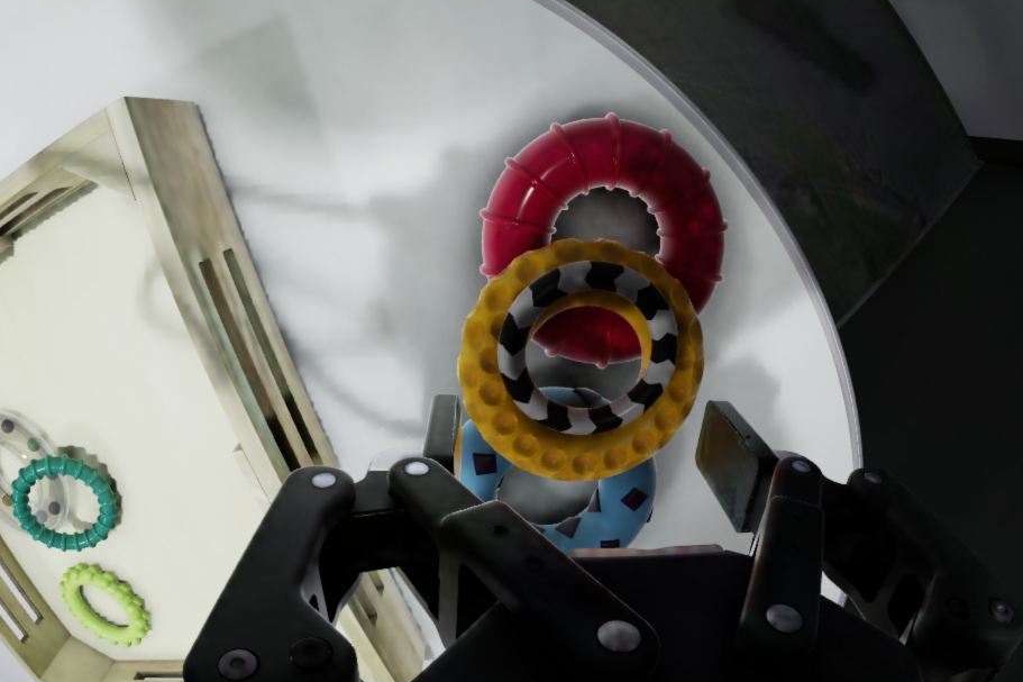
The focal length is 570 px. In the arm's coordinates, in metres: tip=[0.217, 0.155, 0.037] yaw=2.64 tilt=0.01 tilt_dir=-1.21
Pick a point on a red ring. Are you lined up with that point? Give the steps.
Red ring: pixel (611, 163)
Where the gripper would land: (559, 355)
Offset right in the image ≈ 0.014 m
Offset up in the image ≈ 0.073 m
Image right, in the arm's axes = (cos(yaw), sin(yaw)) = (cos(2.64), sin(2.64)) = (-0.877, 0.481)
Image up, in the arm's axes = (-sin(yaw), cos(yaw)) = (-0.481, -0.877)
Move = offset right · image right + offset up · image up = 0.014 · (-0.877, 0.481) + 0.073 · (-0.481, -0.877) = (-0.047, -0.057) m
Goal = tip + move = (0.217, 0.155) + (-0.047, -0.057) = (0.170, 0.098) m
Length of the move = √((-0.047)² + (-0.057)²) = 0.074 m
Lined up (within 0.02 m)? 0.074 ≥ 0.02, so no
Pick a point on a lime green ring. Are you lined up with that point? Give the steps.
Lime green ring: pixel (74, 583)
Where the gripper would land: (559, 355)
Offset right in the image ≈ -0.278 m
Offset up in the image ≈ -0.161 m
Image right, in the arm's axes = (cos(yaw), sin(yaw)) = (cos(2.64), sin(2.64)) = (-0.877, 0.481)
Image up, in the arm's axes = (-sin(yaw), cos(yaw)) = (-0.481, -0.877)
Move = offset right · image right + offset up · image up = -0.278 · (-0.877, 0.481) + (-0.161) · (-0.481, -0.877) = (0.321, 0.007) m
Goal = tip + move = (0.217, 0.155) + (0.321, 0.007) = (0.538, 0.162) m
Length of the move = √(0.321² + 0.007²) = 0.321 m
Lined up (within 0.02 m)? 0.321 ≥ 0.02, so no
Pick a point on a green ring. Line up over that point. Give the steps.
Green ring: pixel (53, 462)
Where the gripper would land: (559, 355)
Offset right in the image ≈ -0.245 m
Offset up in the image ≈ -0.063 m
Image right, in the arm's axes = (cos(yaw), sin(yaw)) = (cos(2.64), sin(2.64)) = (-0.877, 0.481)
Image up, in the arm's axes = (-sin(yaw), cos(yaw)) = (-0.481, -0.877)
Move = offset right · image right + offset up · image up = -0.245 · (-0.877, 0.481) + (-0.063) · (-0.481, -0.877) = (0.245, -0.063) m
Goal = tip + move = (0.217, 0.155) + (0.245, -0.063) = (0.462, 0.092) m
Length of the move = √(0.245² + (-0.063)²) = 0.253 m
Lined up to begin with (within 0.02 m)? 0.253 ≥ 0.02, so no
